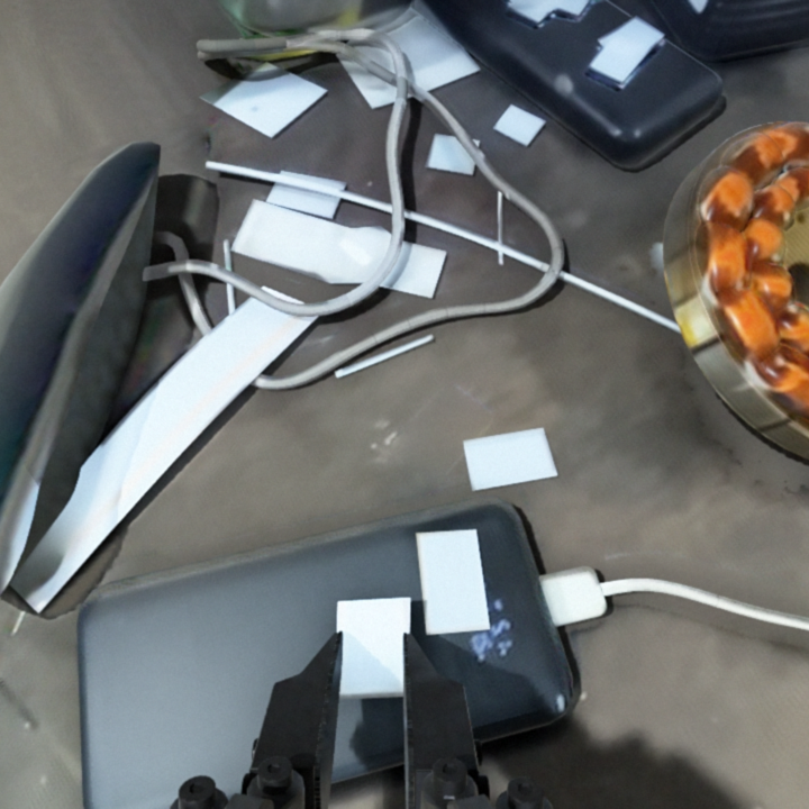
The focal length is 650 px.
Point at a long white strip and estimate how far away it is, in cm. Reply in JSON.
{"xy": [242, 355], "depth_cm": 24.1}
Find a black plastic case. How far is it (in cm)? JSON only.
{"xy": [654, 103], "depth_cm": 27.9}
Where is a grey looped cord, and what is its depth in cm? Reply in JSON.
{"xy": [321, 37], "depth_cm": 30.3}
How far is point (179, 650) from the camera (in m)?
0.193
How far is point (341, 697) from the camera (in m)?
0.175
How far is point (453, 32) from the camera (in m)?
0.310
